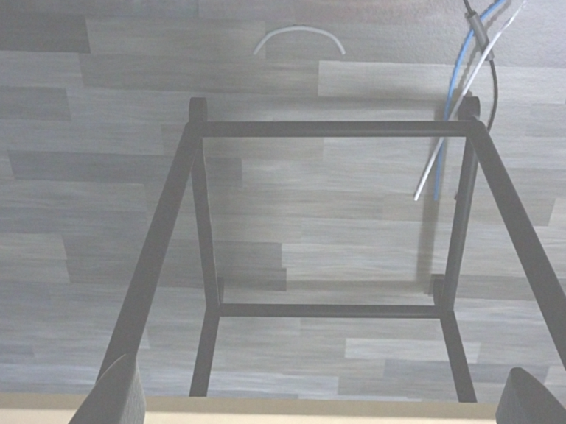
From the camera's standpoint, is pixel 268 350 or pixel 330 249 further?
pixel 268 350

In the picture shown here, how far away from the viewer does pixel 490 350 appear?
60.35 inches

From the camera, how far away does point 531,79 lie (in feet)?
3.78

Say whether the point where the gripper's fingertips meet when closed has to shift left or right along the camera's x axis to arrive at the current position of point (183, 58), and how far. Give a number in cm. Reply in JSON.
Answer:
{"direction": "left", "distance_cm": 18.3}

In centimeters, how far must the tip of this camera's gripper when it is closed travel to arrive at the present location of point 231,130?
100.6

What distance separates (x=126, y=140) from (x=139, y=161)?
50 millimetres

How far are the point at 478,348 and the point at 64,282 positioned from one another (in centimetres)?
95.6

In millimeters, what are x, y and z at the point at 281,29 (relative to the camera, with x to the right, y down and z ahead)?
(-3, -308, 1111)

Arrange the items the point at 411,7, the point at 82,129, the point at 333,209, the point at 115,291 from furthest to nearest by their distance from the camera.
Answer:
the point at 115,291 > the point at 333,209 > the point at 82,129 > the point at 411,7

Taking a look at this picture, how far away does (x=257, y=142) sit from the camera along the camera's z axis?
124.4cm

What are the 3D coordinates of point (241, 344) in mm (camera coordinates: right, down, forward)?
(-98, 312, 1551)

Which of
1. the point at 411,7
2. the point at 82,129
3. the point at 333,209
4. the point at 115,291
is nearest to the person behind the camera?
the point at 411,7

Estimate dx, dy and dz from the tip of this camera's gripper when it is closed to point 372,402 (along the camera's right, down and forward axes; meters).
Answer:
(0.058, 0.109, 0.367)

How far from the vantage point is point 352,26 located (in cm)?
111.1

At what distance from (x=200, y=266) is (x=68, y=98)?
44.6 centimetres

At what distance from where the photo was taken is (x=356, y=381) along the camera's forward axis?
161.0cm

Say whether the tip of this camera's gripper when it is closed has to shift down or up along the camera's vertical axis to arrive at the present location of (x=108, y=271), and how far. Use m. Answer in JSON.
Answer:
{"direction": "down", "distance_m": 0.097}

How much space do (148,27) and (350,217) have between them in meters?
0.53

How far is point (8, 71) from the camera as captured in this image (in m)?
1.18

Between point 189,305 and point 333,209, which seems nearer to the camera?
point 333,209

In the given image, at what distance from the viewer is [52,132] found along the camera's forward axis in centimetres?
124.8

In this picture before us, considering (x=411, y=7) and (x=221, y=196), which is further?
(x=221, y=196)

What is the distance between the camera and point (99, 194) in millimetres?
1324

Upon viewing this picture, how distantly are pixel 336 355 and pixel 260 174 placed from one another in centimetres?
52.6

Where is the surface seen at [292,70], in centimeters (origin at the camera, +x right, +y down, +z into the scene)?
(1.6, -25.0, 115.9)

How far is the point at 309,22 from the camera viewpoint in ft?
3.64

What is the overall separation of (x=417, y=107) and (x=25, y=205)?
80.5cm
